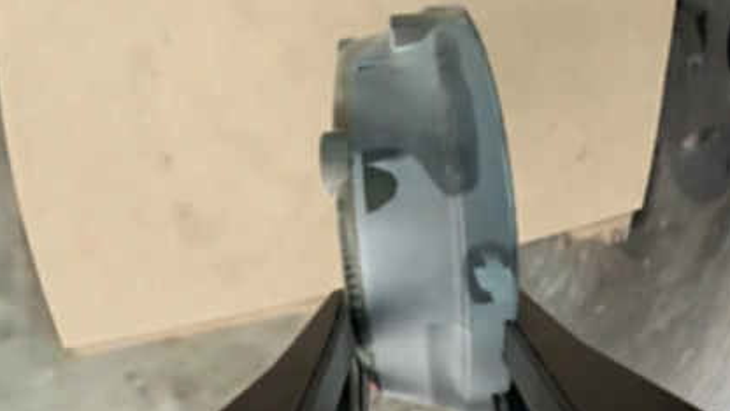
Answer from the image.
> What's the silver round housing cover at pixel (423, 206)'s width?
approximately 0.031 metres
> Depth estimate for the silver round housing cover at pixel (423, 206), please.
approximately 0.079 metres
